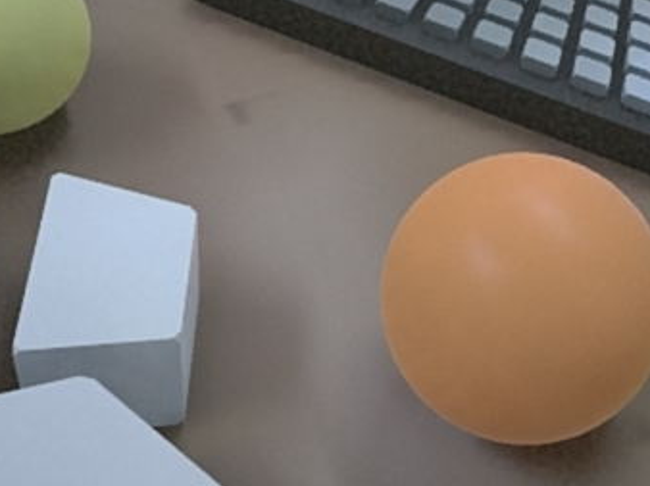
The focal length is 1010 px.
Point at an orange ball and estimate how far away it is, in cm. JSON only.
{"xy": [525, 327], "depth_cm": 23.7}
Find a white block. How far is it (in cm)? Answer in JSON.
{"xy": [112, 294], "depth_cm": 25.5}
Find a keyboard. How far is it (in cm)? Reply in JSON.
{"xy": [481, 12], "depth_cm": 40.6}
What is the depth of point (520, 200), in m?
0.249
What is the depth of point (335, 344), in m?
0.302
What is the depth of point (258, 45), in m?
0.400
